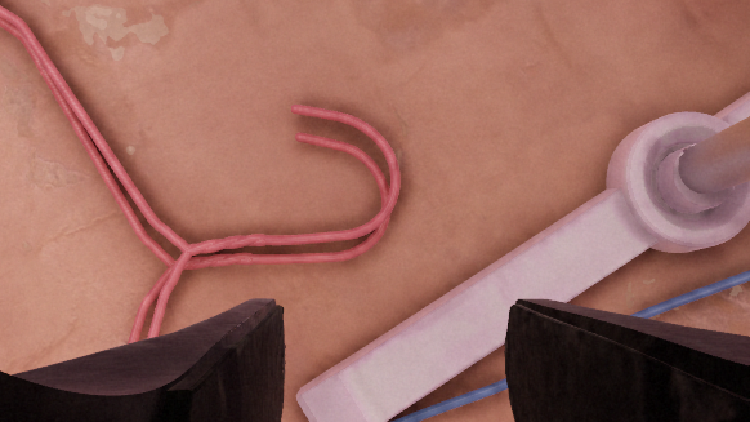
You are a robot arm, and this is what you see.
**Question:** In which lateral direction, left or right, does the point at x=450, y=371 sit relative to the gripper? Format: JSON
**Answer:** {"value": "right"}

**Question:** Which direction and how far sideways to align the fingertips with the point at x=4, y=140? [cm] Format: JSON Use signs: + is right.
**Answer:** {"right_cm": -16.4}

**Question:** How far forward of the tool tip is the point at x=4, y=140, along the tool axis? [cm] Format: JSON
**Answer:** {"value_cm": 22.1}

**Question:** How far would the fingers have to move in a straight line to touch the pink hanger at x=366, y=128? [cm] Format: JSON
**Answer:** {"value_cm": 24.1}

